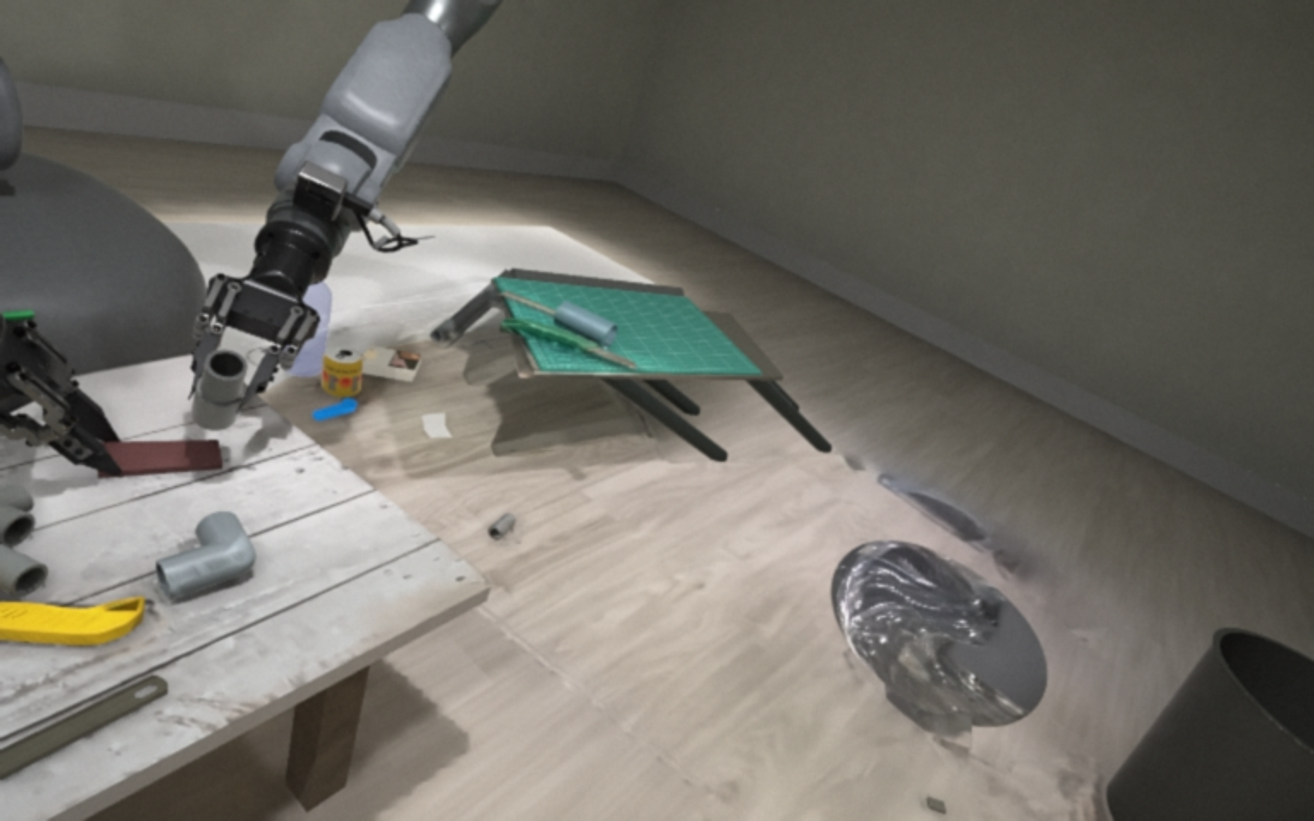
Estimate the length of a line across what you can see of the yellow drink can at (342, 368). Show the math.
Physical size ≈ 8.2 cm
Endpoints: (342, 345), (342, 396)
Apparent size = 396 - 345 = 51 px
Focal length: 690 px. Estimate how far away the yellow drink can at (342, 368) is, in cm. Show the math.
Depth = focal length · physical size / apparent size = 690 · 8.2 / 51 = 110.9 cm
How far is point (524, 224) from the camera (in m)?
2.311
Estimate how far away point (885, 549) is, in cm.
107.8
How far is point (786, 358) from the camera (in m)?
2.021
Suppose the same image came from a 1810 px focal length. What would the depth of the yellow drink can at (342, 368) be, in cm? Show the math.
Depth = focal length · physical size / apparent size = 1810 · 8.2 / 51 = 291.0 cm
